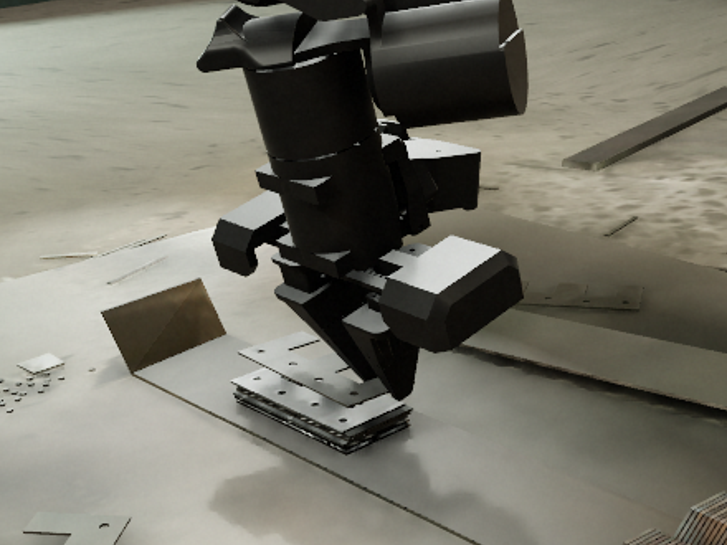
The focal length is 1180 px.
<question>Say the depth of the grey hinge leaf located at (309, 369). [inches]</question>
<answer>26.5in.</answer>
<question>Work out how far the long flat metal strip located at (653, 360) is from the camera's viewpoint. [inches]</question>
<answer>28.9in.</answer>
<question>At what distance from the camera does the point at (372, 478) appear in inches?</question>
<answer>24.4in.</answer>
<question>Of the point at (655, 243) and the flat steel bar located at (618, 146), is the latter farther from the camera? Yes or no?</question>
<answer>Yes.</answer>
<question>What's the depth to the point at (109, 81) in inches?</question>
<answer>78.1in.</answer>
<question>Could you check if the point at (93, 202) is closer to the camera than 30in? Yes or no?</question>
<answer>No.</answer>
<question>The point at (531, 152) — depth in inches?</question>
<answer>52.4in.</answer>
